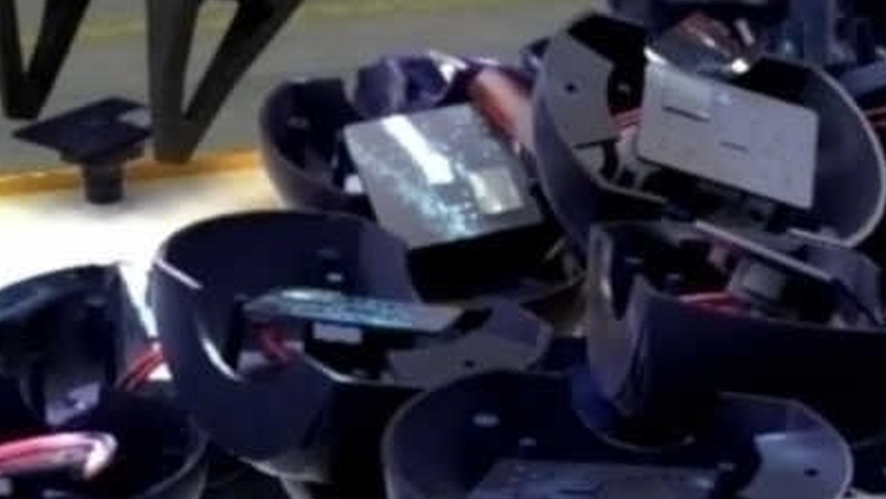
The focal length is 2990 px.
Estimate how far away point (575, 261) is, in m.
0.89
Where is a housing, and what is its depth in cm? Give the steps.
Pixel: (760, 172)
Edge pixels: (507, 132), (870, 129)
Span in the image = √((870 - 507)² + (132 - 129)²) = 363 px
Physical span ≈ 10.4 cm
Depth = focal length × physical span / span in the image = 2990 × 10.4 / 363 = 85.7 cm
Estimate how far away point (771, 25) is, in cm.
101.6
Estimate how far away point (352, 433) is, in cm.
72.6
